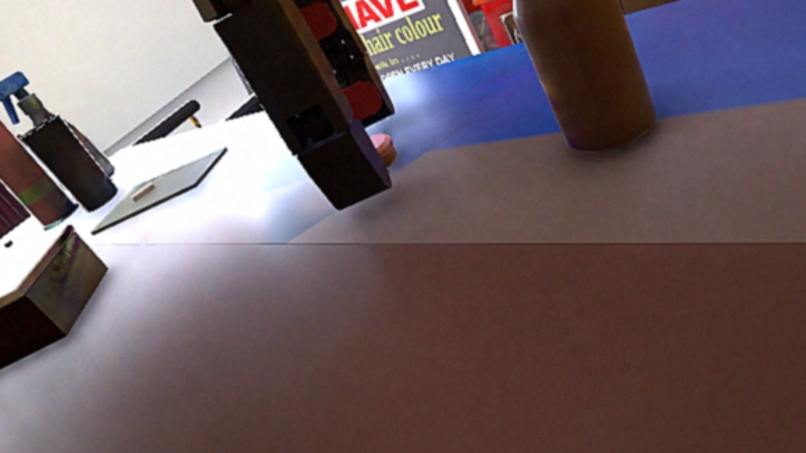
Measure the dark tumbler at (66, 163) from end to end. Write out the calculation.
True size ≈ 12.5 cm
Opposite edges: (37, 125), (100, 206)
Apparent size = √((100 - 37)² + (206 - 125)²) = 103 px
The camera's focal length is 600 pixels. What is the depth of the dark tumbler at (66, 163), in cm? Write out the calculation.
Distance = focal length × true size / apparent size = 600 × 12.5 / 103 = 72.8 cm
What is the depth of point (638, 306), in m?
0.23
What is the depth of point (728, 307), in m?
0.21
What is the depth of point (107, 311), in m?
0.49
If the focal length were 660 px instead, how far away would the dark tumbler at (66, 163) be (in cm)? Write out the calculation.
Distance = focal length × true size / apparent size = 660 × 12.5 / 103 = 80.1 cm
